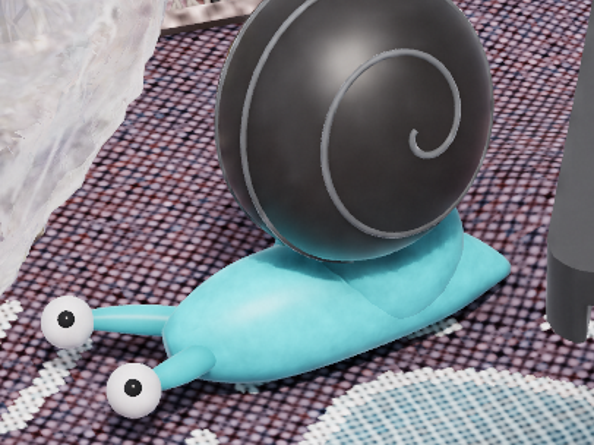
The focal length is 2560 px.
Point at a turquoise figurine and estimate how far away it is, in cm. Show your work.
Pixel: (395, 148)
Edges: (214, 382), (466, 19)
Size in the image = sqrt((466 - 214)^2 + (382 - 19)^2) = 442 px
Actual size ≈ 9.6 cm
Distance from the camera = focal length * actual size / size in the image = 2560 * 9.6 / 442 = 55.6 cm
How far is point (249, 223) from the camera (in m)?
0.62
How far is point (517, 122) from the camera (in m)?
0.65
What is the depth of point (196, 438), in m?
0.55
